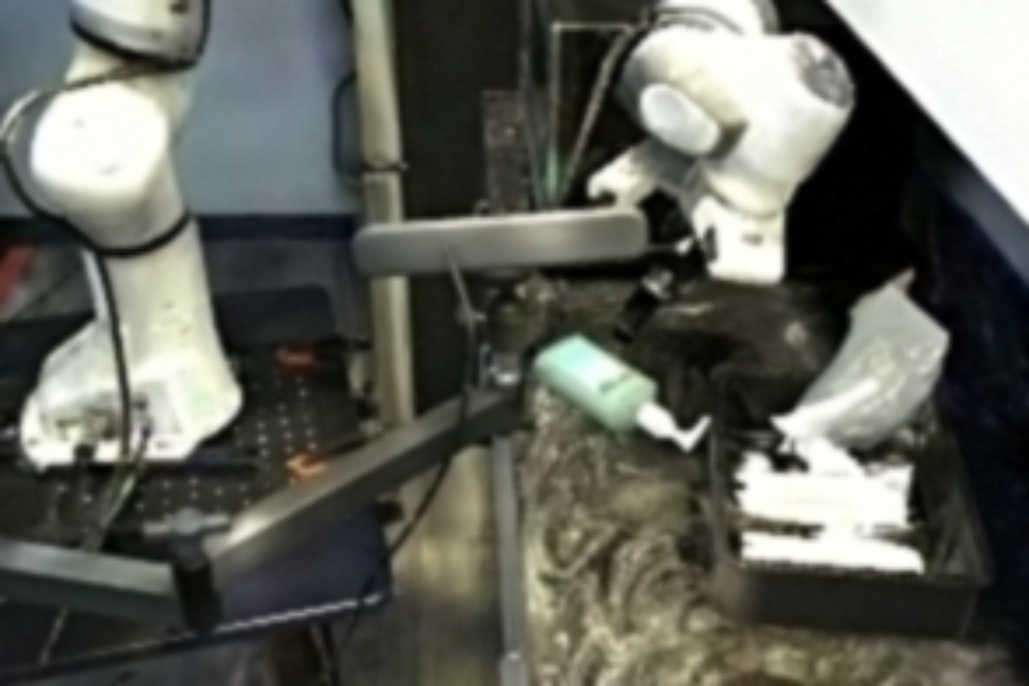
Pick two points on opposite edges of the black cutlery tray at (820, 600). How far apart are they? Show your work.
Physical span ~ 24.4 cm
Edges: (714, 502), (976, 502)
Span in the image = 976 - 714 = 262 px
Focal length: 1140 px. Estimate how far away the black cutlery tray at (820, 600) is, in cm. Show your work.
Distance from the camera = focal length * physical span / span in the image = 1140 * 24.4 / 262 = 106.2 cm
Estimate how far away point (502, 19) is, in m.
1.946
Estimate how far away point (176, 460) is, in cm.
119.6
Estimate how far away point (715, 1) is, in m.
0.960
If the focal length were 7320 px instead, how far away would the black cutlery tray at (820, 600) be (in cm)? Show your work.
Distance from the camera = focal length * physical span / span in the image = 7320 * 24.4 / 262 = 681.7 cm
